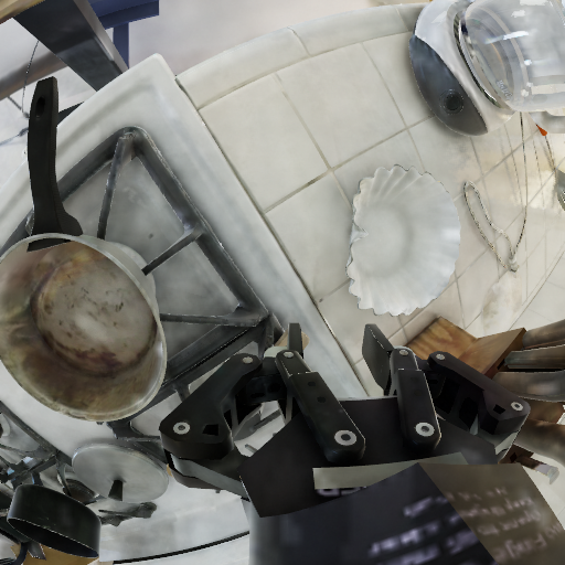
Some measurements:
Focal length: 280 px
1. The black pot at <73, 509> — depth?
around 9.9 inches
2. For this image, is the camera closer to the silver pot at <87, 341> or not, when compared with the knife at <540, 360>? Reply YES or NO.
NO
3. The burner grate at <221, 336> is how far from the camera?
around 10.8 inches
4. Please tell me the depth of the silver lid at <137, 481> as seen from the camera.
around 11.5 inches
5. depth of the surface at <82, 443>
around 11.0 inches
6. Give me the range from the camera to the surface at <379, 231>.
around 11.2 inches
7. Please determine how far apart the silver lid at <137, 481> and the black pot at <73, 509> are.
around 6.6 inches
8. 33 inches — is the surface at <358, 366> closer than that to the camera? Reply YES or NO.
YES
